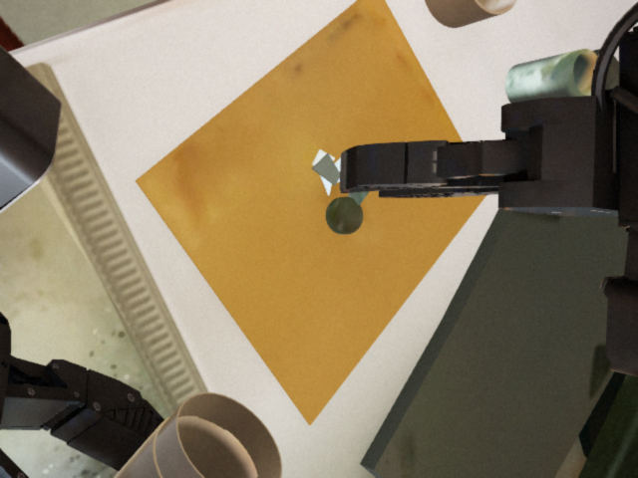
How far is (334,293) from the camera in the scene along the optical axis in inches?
20.56

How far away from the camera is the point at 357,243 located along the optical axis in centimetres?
53.2

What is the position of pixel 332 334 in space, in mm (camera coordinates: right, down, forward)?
(9, 66, 522)

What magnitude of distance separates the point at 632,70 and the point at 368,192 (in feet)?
0.664

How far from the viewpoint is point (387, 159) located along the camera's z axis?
44.2cm

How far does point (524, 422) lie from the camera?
1.991 ft

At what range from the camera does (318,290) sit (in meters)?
0.515

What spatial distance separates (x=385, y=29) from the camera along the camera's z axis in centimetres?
54.2

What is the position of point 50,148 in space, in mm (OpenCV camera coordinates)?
(-79, -27, 222)

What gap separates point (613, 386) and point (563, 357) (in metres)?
0.082

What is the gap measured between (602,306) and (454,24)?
279 mm

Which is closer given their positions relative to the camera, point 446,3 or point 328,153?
point 328,153

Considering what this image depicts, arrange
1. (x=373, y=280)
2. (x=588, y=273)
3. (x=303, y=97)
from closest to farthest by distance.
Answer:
1. (x=303, y=97)
2. (x=373, y=280)
3. (x=588, y=273)

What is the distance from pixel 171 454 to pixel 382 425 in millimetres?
262

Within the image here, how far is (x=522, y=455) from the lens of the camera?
60.6 cm

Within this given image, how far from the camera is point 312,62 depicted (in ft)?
1.671

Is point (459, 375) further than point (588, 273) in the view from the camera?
No
